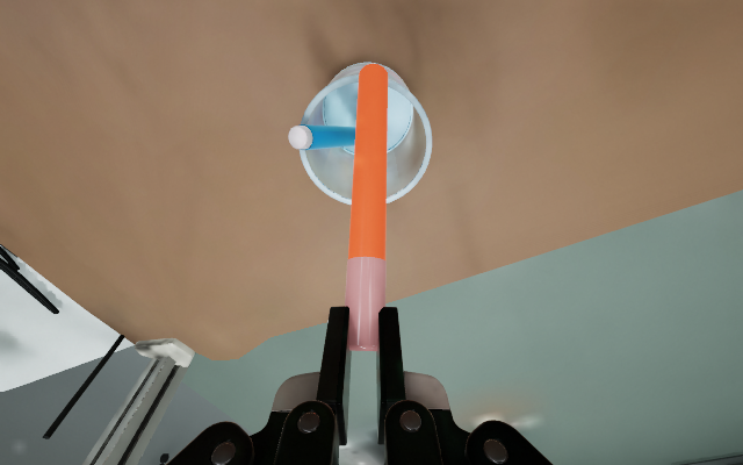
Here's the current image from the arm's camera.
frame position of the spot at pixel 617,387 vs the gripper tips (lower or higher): Lower.
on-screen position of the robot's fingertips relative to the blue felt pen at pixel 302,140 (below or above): Below.
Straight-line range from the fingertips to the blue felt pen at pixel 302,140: 118 mm.
